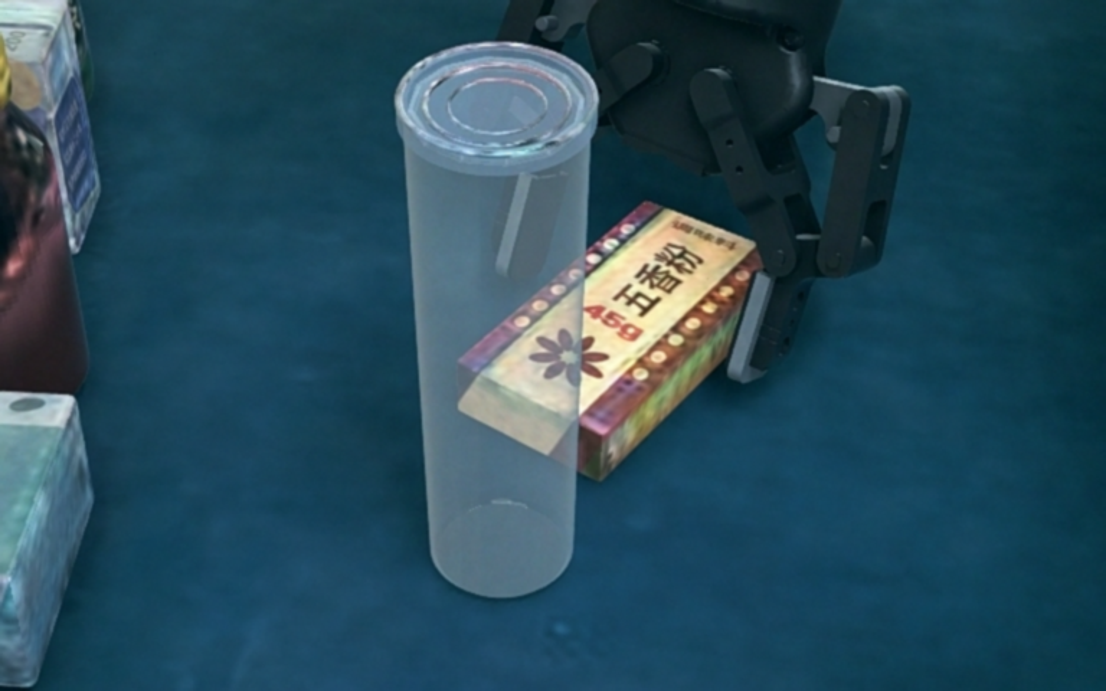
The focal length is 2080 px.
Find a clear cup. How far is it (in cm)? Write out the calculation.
Location: (481, 324)
Edge pixels: (419, 369), (580, 369)
Size in the image = 580 − 419 = 161 px
Physical size ≈ 4.5 cm
Depth = focal length × physical size / size in the image = 2080 × 4.5 / 161 = 58.1 cm
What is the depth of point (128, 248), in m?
0.756
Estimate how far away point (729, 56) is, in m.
0.654
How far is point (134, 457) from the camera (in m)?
0.672
